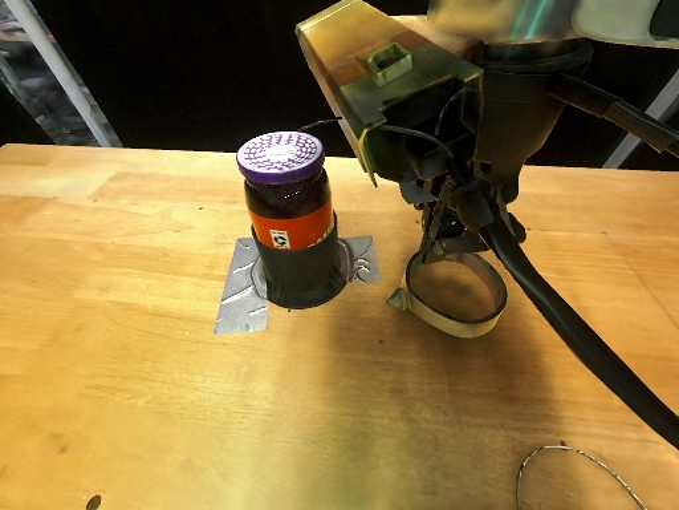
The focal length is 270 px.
The spot at (x=483, y=428) sits 20.0 centimeters from the camera.
The ring @ (x=452, y=326) is at a depth of 21.3 centimeters.
Given the spot at (x=313, y=331) and the spot at (x=218, y=428), the farther one from the lens is the spot at (x=313, y=331).
By my estimate, the black jar holder @ (x=252, y=286) is 28.5 centimeters from the camera.
Of the spot at (x=25, y=136) and the spot at (x=98, y=199), the one farther from the camera is the spot at (x=25, y=136).
The distance from the camera to the spot at (x=430, y=153) is 7.1 centimeters.
The black jar holder @ (x=252, y=286) and the ring @ (x=452, y=326) sit about 19.6 centimeters from each other.
The camera sees the spot at (x=110, y=222) at a depth of 35.8 centimeters.
